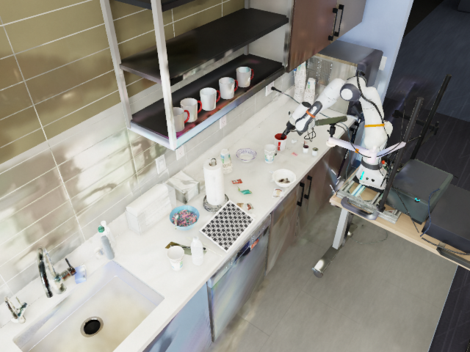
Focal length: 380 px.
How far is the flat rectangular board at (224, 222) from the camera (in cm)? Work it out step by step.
Physical size ≈ 19.7 cm
Endpoints: (215, 214), (240, 236)
Size in pixels = √((240 − 215)² + (236 − 214)²) = 33 px
Depth = focal length × physical size / size in pixels = 380 × 19.7 / 33 = 226.8 cm
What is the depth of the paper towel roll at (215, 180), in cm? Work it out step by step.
Physical size ≈ 11.2 cm
Endpoints: (204, 182), (223, 180)
Size in pixels = √((223 − 204)² + (182 − 180)²) = 19 px
Depth = focal length × physical size / size in pixels = 380 × 11.2 / 19 = 224.0 cm
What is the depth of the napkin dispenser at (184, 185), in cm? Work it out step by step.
Physical size ≈ 18.5 cm
Endpoints: (175, 174), (193, 197)
Size in pixels = √((193 − 175)² + (197 − 174)²) = 29 px
Depth = focal length × physical size / size in pixels = 380 × 18.5 / 29 = 242.4 cm
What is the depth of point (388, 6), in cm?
301.1
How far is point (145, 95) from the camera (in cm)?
195.4
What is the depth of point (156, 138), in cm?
182.6
